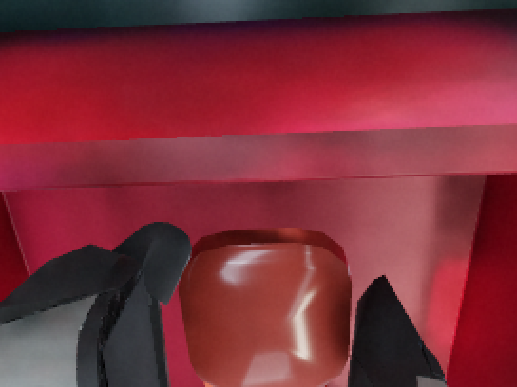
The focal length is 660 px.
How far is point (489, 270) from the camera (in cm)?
15.1
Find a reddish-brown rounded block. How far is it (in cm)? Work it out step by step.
Position in the image: (270, 306)
Opposite edges: (181, 310), (351, 310)
Apparent span = 351 - 181 = 170 px
Actual span: about 3.3 cm
Distance from the camera = focal length * actual span / apparent span = 660 * 3.3 / 170 = 12.8 cm
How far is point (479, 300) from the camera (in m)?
0.158
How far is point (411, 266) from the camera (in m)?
0.167
